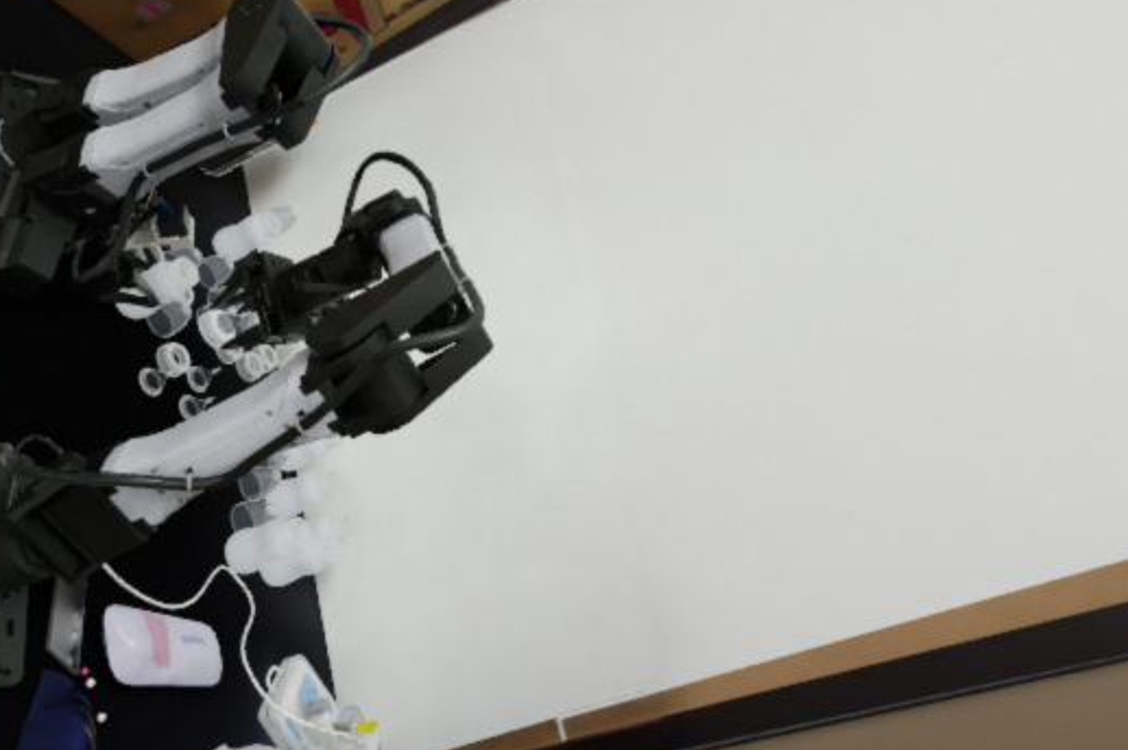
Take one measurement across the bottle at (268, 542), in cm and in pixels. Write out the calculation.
True size ≈ 10.2 cm
Opposite edges: (226, 559), (307, 527)
Size in the image = √((307 - 226)² + (559 - 527)²) = 87 px
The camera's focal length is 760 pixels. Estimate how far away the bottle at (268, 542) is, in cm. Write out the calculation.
Depth = focal length · true size / size in the image = 760 · 10.2 / 87 = 89.1 cm
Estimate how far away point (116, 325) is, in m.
0.922
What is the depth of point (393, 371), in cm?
57.4
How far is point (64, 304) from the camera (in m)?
0.860
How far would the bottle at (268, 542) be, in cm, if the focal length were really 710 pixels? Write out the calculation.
Depth = focal length · true size / size in the image = 710 · 10.2 / 87 = 83.2 cm
